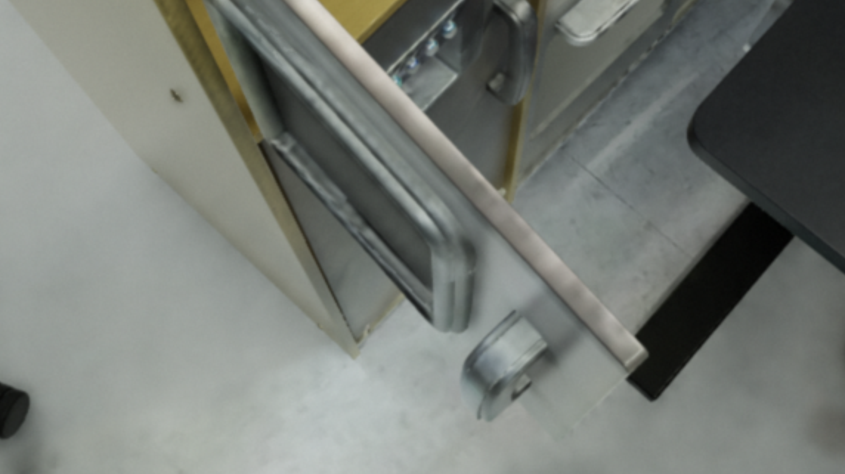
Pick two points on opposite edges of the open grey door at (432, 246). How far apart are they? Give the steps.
Physical size ≈ 21.8 cm
Edge pixels: (202, 1), (589, 413)
Apparent size = √((589 − 202)² + (413 − 1)²) = 565 px
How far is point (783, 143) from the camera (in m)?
0.66
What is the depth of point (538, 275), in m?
0.34
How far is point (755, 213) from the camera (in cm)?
134.7
